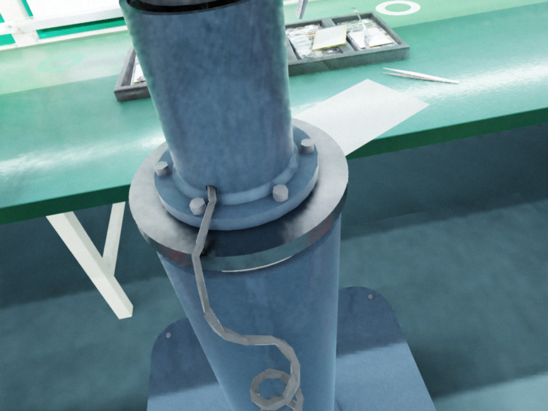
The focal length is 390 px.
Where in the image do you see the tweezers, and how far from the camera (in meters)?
(411, 76), 0.626 meters

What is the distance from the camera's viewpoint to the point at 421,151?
1653 millimetres

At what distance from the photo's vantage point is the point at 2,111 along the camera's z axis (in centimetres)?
67.6

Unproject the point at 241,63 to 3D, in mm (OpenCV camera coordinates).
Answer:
(-16, -71, 194)

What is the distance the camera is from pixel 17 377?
1.09m

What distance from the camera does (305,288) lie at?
0.938 ft

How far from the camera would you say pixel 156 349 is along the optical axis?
32.80 inches

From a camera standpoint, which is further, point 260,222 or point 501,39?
point 501,39

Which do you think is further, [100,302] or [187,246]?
[100,302]

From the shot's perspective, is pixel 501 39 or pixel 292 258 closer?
pixel 292 258

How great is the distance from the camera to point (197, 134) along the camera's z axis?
0.719 feet

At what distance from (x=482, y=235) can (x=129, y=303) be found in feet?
3.83

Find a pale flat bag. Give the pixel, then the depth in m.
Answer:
(345, 124), 0.544 m

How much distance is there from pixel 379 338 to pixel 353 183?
0.83m

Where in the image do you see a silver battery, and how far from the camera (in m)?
[333,38], 0.706 m

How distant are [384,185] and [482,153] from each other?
1.500ft

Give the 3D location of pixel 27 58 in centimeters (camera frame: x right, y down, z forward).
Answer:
(-55.5, -33.0, 87.4)

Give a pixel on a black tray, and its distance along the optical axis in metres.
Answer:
(374, 57), 0.664 metres

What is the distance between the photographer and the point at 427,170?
1565 mm

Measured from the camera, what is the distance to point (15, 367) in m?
1.12

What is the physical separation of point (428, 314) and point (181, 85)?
1106mm
